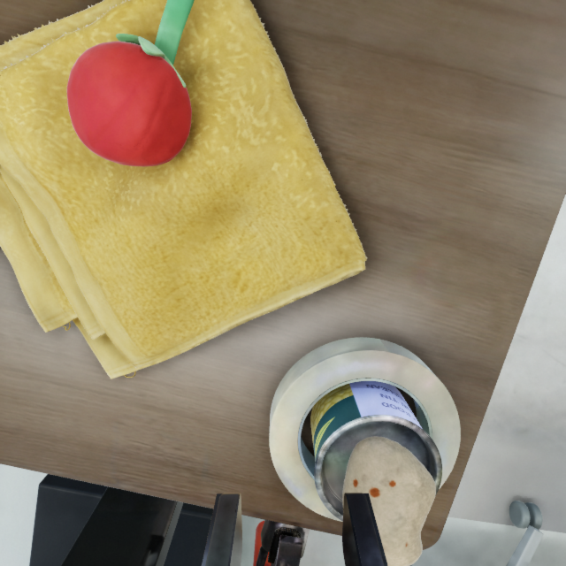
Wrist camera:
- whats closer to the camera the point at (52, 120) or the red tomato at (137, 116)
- The red tomato at (137, 116)
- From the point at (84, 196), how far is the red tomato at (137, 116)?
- 7.6 cm
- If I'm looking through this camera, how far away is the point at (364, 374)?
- 24.3 cm
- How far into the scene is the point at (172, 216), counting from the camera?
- 21.9 cm
